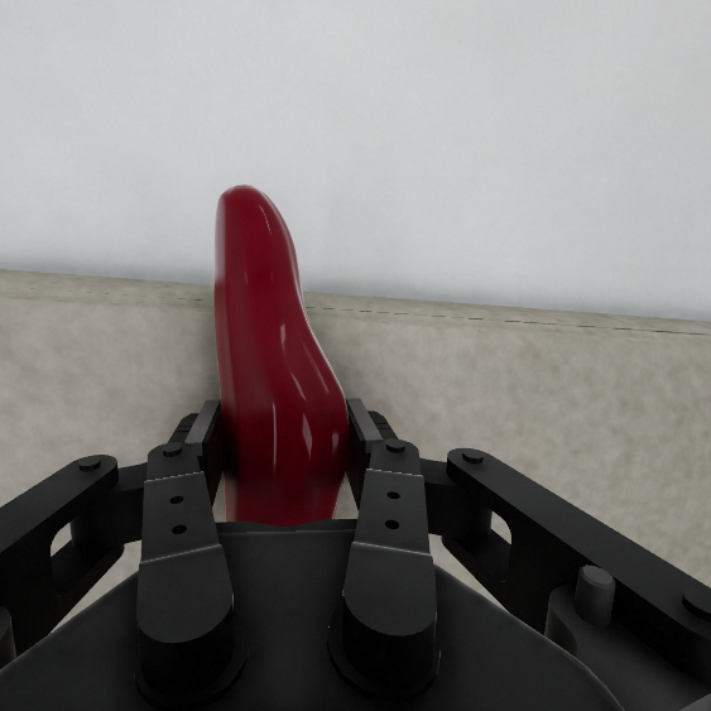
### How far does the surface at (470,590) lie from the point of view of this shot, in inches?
2.9 inches

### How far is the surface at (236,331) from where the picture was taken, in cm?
12.3 centimetres

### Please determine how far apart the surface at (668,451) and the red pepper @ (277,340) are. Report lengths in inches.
6.9 inches

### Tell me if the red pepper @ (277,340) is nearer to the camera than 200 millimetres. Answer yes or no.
Yes

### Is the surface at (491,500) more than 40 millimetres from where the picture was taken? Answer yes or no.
Yes

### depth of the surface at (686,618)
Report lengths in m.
0.071 metres

